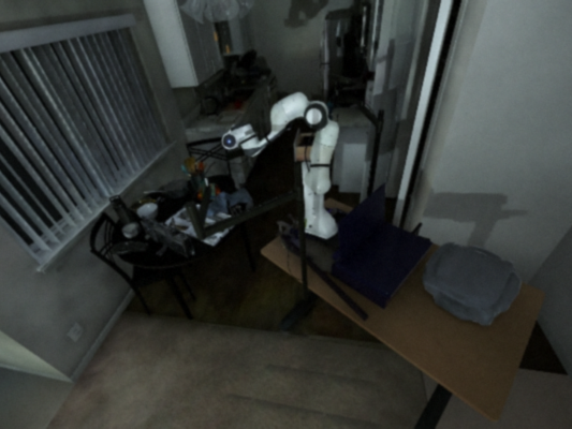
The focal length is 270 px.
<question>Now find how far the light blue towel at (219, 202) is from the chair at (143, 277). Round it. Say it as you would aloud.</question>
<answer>Three feet</answer>
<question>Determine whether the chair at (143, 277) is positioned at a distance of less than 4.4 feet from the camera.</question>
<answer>No</answer>
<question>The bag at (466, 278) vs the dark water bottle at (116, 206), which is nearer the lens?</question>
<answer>The bag</answer>
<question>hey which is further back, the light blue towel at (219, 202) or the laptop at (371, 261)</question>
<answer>The light blue towel</answer>
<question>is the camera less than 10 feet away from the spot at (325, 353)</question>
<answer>Yes</answer>
